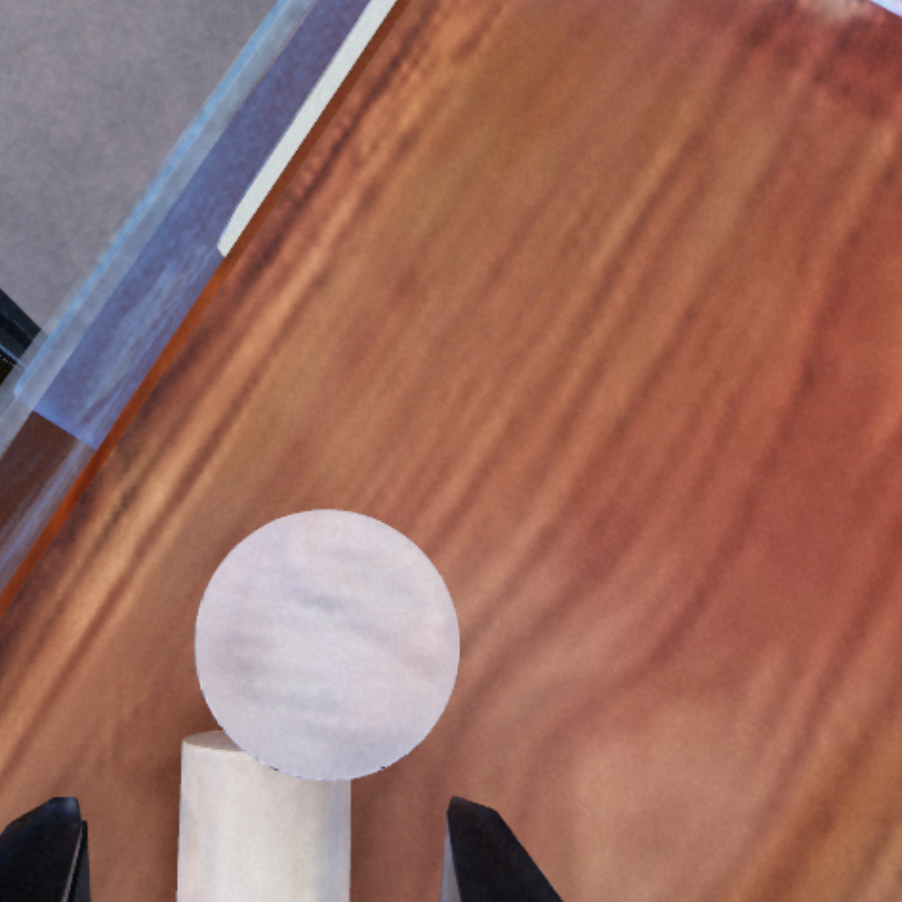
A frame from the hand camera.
Point (262, 492) lies ahead of the gripper tips, along the gripper axis, by 6 centimeters.
The up/down offset of point (262, 492) from the tool axis, in the tool frame, is 4 centimeters up.
